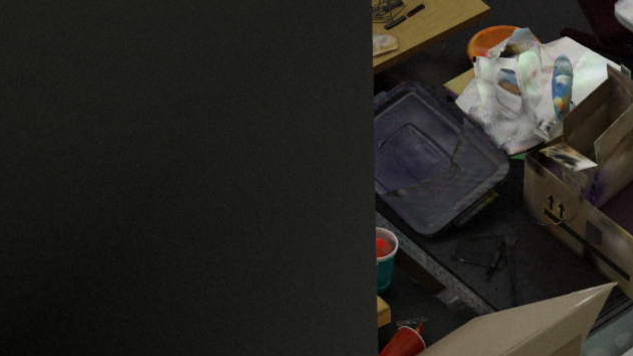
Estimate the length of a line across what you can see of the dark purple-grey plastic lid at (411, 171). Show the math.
True size ≈ 26.7 cm
Edges: (382, 202), (464, 116)
Apparent size = √((464 − 382)² + (202 − 116)²) = 119 px
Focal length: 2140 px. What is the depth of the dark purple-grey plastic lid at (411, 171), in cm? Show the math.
Distance from the camera = focal length × true size ÷ apparent size = 2140 × 26.7 ÷ 119 = 480.2 cm
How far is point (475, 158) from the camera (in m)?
4.620
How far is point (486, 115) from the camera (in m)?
4.671
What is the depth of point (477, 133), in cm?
463.7
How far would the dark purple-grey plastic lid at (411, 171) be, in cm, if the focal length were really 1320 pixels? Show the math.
Distance from the camera = focal length × true size ÷ apparent size = 1320 × 26.7 ÷ 119 = 296.2 cm
